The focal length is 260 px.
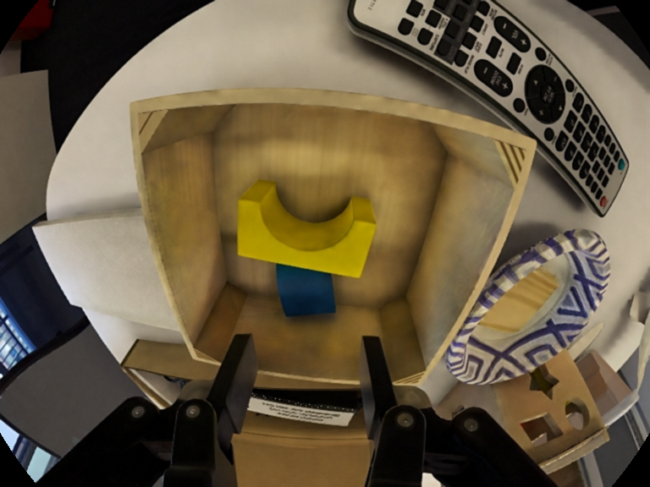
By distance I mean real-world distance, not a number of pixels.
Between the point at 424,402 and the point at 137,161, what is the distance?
12.2 centimetres

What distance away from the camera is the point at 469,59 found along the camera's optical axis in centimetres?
7.8

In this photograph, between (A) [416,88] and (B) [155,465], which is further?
(A) [416,88]

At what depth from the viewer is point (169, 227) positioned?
0.09 meters

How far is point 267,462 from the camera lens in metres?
0.22

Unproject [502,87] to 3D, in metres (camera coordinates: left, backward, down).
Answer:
(-0.078, -0.080, -0.068)

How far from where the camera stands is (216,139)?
12.1cm

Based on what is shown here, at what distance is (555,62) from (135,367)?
392 millimetres

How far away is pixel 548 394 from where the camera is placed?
0.519 feet

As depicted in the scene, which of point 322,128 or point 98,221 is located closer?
point 322,128

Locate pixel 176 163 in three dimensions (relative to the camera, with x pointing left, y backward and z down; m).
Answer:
(0.061, -0.091, -0.033)

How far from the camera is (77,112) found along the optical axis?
0.73 m

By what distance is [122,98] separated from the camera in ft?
0.36

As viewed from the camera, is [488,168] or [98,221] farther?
[98,221]

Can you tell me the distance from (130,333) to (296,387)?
0.705 feet

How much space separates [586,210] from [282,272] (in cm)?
22.9

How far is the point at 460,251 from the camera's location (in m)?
0.10

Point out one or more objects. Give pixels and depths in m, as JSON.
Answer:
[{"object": "yellow block", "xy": [300, 249], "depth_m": 0.116}, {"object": "remote control", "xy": [543, 101], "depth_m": 0.079}]
